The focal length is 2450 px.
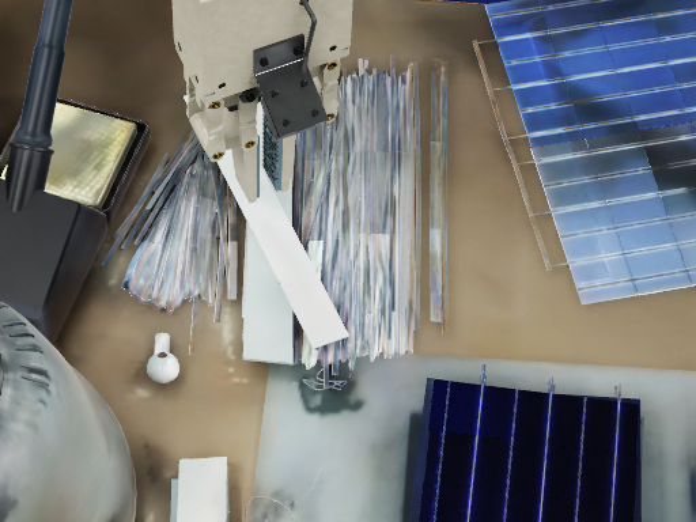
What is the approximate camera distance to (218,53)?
1.204 m

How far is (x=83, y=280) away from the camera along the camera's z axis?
135.2cm

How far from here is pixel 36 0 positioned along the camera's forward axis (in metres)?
1.462

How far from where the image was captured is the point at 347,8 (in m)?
1.220

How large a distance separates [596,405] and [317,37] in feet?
0.802

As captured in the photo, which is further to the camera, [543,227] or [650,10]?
[650,10]

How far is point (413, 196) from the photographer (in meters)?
1.391

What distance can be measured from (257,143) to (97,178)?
12.9 centimetres

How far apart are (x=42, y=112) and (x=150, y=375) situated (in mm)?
153

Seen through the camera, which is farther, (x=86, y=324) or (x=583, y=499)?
(x=86, y=324)

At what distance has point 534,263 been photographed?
1370 mm

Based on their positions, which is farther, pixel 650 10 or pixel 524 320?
pixel 650 10

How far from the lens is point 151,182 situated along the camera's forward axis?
1.390 metres

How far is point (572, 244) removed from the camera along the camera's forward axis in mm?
1376

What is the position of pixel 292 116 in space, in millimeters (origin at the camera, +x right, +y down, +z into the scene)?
(-28, -72, 1227)

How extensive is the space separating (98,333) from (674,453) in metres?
0.318

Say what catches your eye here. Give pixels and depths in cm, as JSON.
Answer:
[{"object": "soldering iron", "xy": [57, 12], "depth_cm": 131.5}, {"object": "white strip", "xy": [267, 226], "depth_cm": 136.1}]

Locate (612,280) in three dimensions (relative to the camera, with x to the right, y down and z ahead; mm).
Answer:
(147, 11, 1363)
